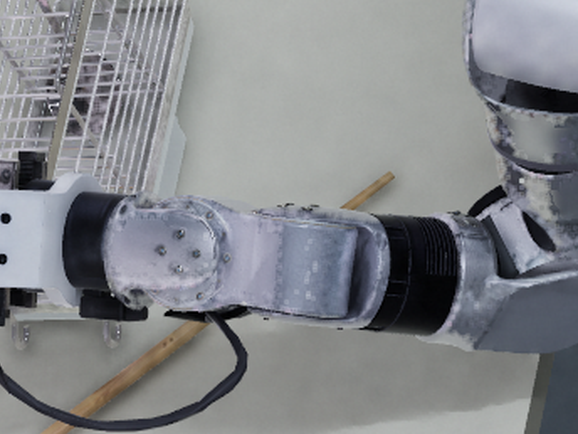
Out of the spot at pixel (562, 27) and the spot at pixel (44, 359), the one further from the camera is the spot at pixel (44, 359).
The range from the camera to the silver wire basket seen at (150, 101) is 2.72 m.
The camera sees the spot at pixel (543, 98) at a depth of 2.39 m.
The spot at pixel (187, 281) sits 2.43 m from the camera.
